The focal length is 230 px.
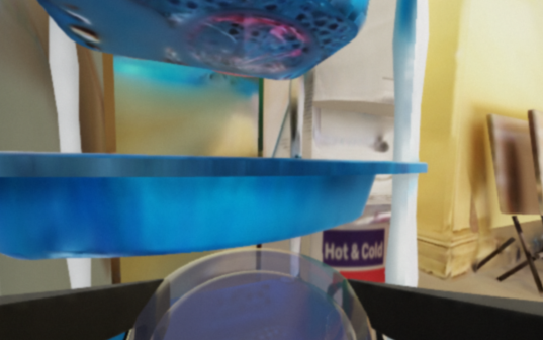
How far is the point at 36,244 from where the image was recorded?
0.461ft

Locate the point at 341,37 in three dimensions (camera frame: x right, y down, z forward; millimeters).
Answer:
(84, -158, 294)

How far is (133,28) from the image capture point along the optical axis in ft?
0.907

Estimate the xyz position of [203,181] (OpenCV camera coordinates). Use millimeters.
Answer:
(-44, 8, 151)

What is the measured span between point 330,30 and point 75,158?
280 millimetres

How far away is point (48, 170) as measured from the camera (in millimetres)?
100

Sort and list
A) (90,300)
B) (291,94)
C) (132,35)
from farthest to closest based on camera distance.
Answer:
(291,94) > (132,35) > (90,300)

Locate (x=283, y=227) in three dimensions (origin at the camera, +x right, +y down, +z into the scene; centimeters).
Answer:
(1.0, 4.7, 18.8)

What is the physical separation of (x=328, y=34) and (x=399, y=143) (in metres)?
0.152

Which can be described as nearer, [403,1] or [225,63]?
[403,1]

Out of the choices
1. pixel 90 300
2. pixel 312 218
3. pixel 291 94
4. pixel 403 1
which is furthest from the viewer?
pixel 291 94

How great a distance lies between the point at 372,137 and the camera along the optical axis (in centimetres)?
63.1

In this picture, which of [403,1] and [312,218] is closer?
[312,218]

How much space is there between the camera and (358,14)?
0.257 meters

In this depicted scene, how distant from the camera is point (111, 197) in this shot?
0.457ft

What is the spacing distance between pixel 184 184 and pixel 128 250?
0.059m

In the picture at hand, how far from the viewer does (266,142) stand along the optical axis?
28.78 inches

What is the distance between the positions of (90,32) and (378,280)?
660 millimetres

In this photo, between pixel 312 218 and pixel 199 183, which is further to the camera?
pixel 312 218

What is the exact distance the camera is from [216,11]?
24.5cm

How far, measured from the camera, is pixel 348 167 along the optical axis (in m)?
0.165

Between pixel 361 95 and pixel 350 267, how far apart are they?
0.368m

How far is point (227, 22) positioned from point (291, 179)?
0.199 m
